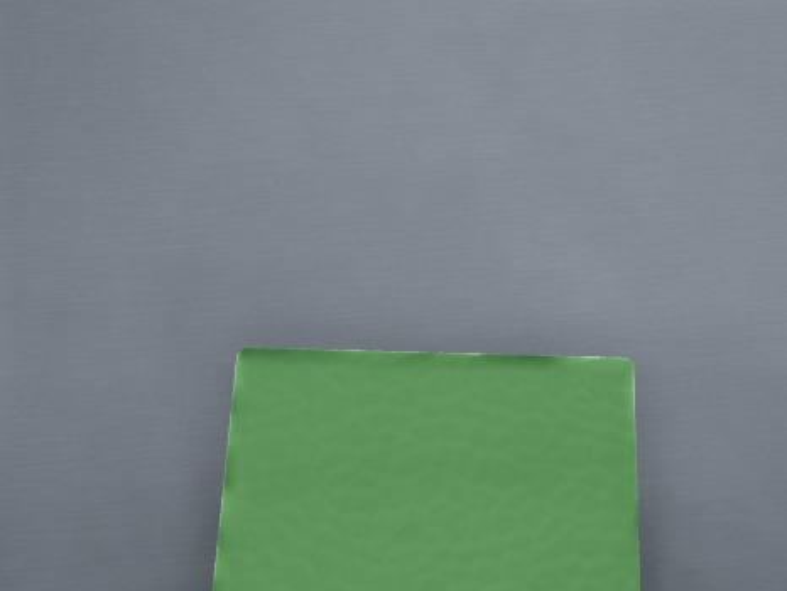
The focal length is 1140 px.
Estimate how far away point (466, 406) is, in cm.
17.2
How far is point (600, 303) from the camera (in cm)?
24.6
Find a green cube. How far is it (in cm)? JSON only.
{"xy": [394, 517], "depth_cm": 16.5}
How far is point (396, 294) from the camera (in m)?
0.244
